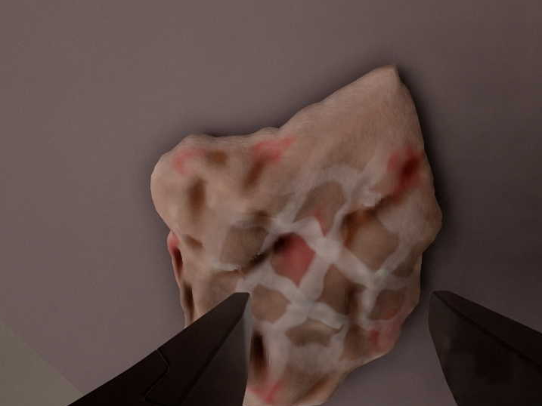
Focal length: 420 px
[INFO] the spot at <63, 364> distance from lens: 16.9cm
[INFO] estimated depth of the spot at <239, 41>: 13.2cm
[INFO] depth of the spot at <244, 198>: 11.5cm
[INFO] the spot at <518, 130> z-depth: 13.7cm
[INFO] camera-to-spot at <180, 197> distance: 12.3cm
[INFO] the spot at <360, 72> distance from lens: 13.3cm
